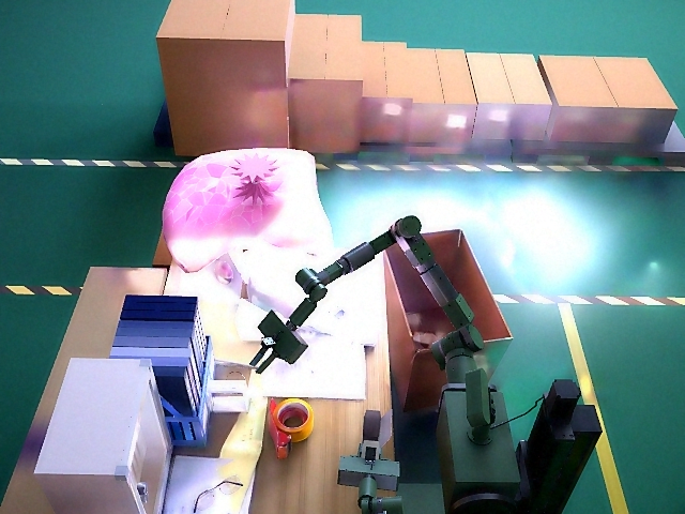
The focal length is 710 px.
How far does the camera sit from the blue file holder at (201, 438)?
Answer:
Somewhere near 1.95 metres.
How far is the binder at (173, 390) from where the picture was taken?
Answer:
The camera is 1.81 metres from the binder at (173, 390).
Compute the depth of the pink bag at (237, 216) in camera coordinates.
Answer:
Somewhere near 2.49 metres.
What's the camera depth reading for the long yellow paper at (240, 447)?
Answer:
Roughly 1.98 metres.
Who is nearer to the camera, the surface at (452, 240) or the grey case at (99, 449)?
Answer:
Pretty sure it's the grey case at (99, 449).
how far away is the surface at (374, 451) from the camera in this shot
Answer:
The surface at (374, 451) sits about 1.83 metres away.
Give me the depth of the thin framed glasses at (226, 486).
Answer:
I'd say 1.89 metres.
